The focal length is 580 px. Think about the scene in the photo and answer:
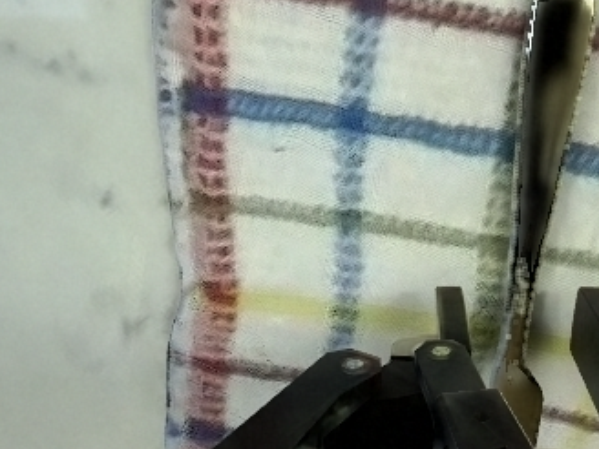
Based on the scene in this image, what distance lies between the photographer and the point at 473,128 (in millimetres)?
160

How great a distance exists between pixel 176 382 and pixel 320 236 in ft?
0.240

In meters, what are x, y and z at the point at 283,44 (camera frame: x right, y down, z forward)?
(-0.001, -0.045, 0.166)

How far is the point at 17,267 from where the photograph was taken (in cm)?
20.5

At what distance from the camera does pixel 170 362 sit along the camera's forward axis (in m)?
0.201

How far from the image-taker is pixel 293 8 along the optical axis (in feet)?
0.534

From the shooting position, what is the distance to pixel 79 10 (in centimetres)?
17.8

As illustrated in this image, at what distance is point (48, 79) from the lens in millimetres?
185

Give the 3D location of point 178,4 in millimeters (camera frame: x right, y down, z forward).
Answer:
(-28, -54, 168)

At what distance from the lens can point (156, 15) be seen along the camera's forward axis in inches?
6.69

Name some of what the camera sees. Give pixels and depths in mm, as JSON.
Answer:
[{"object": "knife", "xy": [545, 146], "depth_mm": 152}]

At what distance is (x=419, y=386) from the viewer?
117mm
